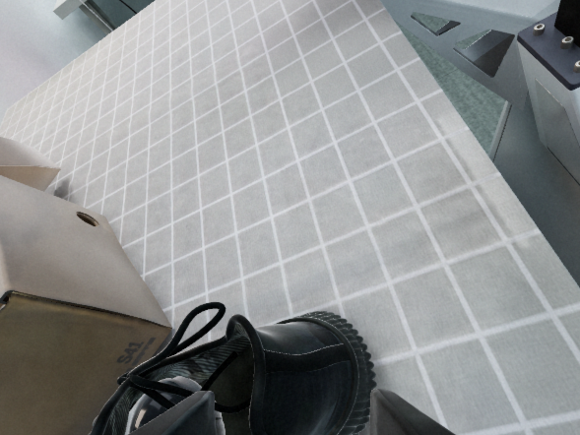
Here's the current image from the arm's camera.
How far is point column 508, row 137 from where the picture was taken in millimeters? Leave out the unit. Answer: 534
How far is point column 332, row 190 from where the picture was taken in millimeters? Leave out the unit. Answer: 270
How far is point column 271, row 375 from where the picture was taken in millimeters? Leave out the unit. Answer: 125
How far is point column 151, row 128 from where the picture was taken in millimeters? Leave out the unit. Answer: 456
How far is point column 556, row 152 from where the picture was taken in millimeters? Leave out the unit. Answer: 385
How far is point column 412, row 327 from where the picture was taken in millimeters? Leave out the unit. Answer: 193
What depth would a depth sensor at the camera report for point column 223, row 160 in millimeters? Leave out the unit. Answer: 354
